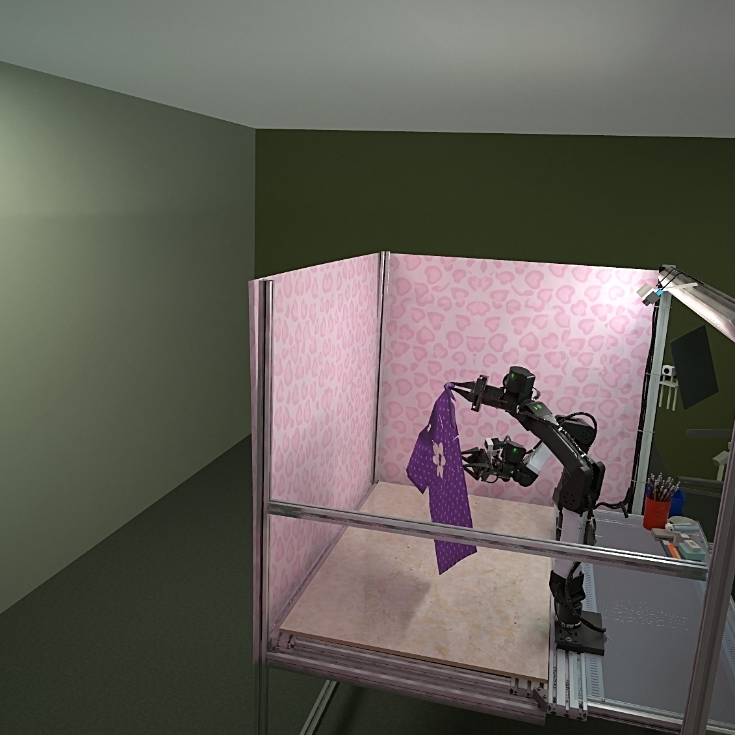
### Compute the depth of point column 511, row 295 in camera coordinates. In m, please.
2.77

### Along the viewing direction, how far away is point column 434, row 409? In m, please.
2.20

### In this picture, how far from the camera is point column 373, row 365? In m, please.
2.89

### How far away does point column 544, row 525 sit from the point where this was shot? In m, please.
2.65

### Find the real distance, not the image one, between point column 511, row 295 and point column 317, row 681. In m, please.
1.72

